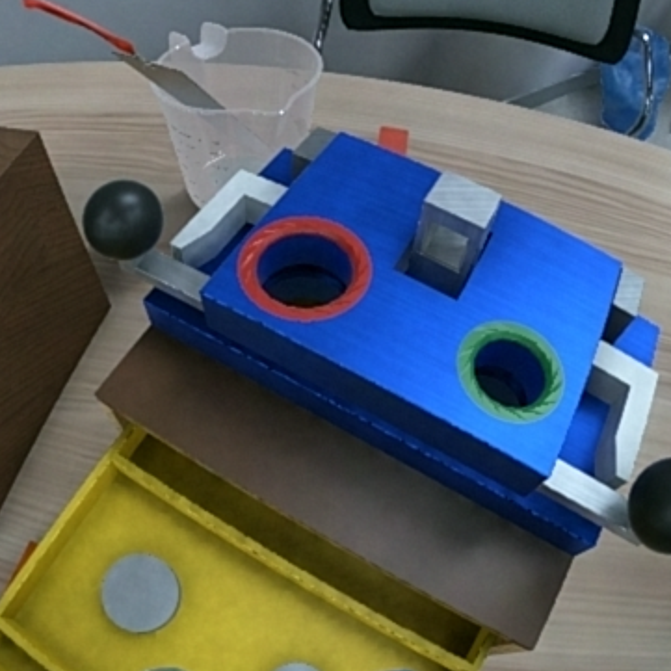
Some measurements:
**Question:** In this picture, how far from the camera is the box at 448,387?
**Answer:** ~12.9 cm

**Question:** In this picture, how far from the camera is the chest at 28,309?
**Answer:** ~23.2 cm

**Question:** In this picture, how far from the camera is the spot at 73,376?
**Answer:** ~28.5 cm

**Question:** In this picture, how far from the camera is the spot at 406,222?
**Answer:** ~15.5 cm

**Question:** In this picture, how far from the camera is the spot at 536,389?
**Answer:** ~14.0 cm

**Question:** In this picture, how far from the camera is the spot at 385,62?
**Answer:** ~114.6 cm

